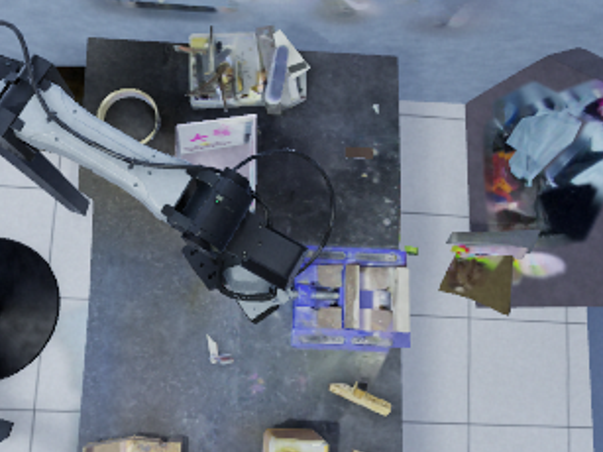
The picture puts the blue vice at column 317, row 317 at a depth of 106.7 cm.
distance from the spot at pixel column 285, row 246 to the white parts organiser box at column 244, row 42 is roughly 51.8 cm
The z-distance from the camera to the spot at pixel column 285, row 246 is 72.9 cm.
